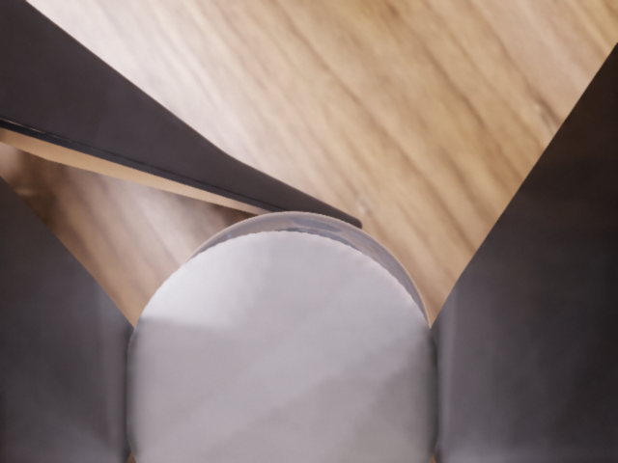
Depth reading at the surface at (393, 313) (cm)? 7.2 cm
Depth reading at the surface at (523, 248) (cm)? 4.6 cm
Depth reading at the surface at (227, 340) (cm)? 7.3 cm
